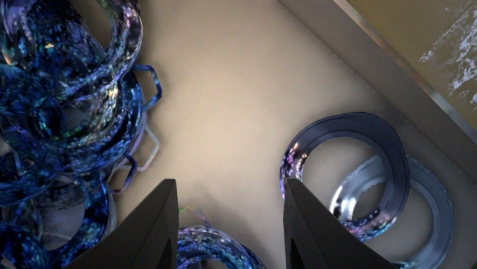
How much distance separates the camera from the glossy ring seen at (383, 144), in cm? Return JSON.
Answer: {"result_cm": 25.1}
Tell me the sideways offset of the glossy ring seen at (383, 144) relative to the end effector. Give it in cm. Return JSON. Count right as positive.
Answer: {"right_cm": 8.3}
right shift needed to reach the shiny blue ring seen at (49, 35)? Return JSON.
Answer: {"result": false}
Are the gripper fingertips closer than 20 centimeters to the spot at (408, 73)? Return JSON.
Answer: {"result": true}
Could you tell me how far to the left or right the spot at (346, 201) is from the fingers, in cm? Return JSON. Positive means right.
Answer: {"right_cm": 6.3}
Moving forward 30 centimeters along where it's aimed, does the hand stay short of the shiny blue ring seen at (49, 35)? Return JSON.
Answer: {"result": false}
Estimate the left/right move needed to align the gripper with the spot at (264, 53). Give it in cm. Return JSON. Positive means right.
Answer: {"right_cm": 1.8}
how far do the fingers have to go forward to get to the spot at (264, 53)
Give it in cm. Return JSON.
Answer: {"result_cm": 15.5}
